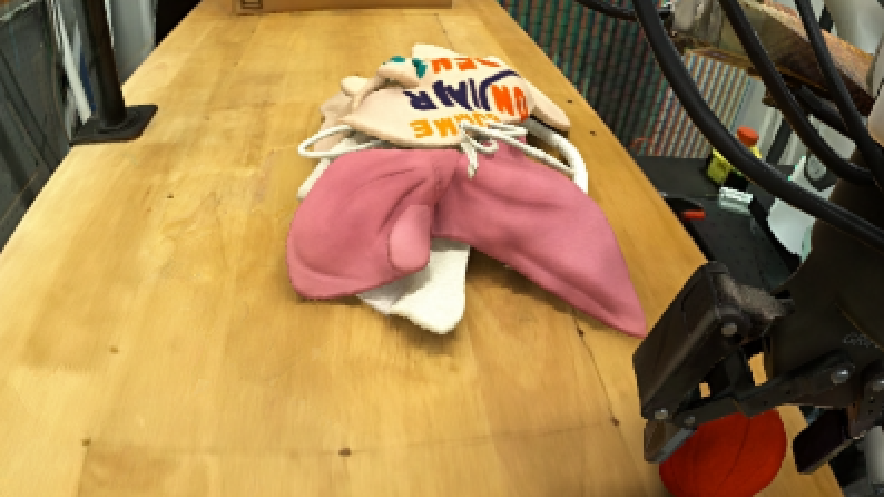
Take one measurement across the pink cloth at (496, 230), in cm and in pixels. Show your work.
Physical span: about 21.6 cm
Edge pixels: (298, 207), (618, 245)
Apparent span = sqrt((618 - 298)^2 + (245 - 207)^2) = 322 px
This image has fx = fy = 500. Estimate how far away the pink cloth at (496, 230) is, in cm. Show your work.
Depth = focal length * physical span / apparent span = 500 * 21.6 / 322 = 33.5 cm
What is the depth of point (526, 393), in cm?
27.2
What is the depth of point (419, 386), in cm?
27.2
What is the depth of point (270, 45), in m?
0.67
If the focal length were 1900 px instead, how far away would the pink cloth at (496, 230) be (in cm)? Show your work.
Depth = focal length * physical span / apparent span = 1900 * 21.6 / 322 = 127.5 cm
